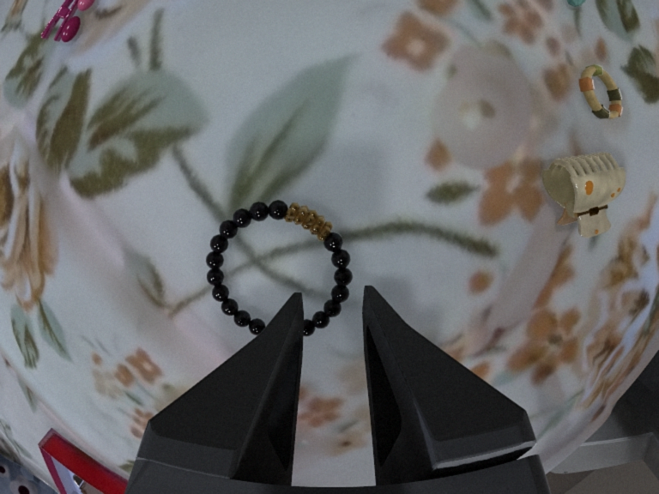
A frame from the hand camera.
Seen from the wrist camera, the pink hair clip at pixel (68, 33) is offset from the fingertips by 5 in to the left.
Along where the gripper points, the separation between its tips and the pink hair clip at pixel (68, 33) is 2 in.
The TCP must translate sideways to align with the striped beige ring at pixel (596, 110), by 5 in to the right.
The side of the gripper that the point at (588, 228) is on is the right.
With respect to the gripper tips, the lateral displacement of the point at (603, 200) is 5 in to the right.
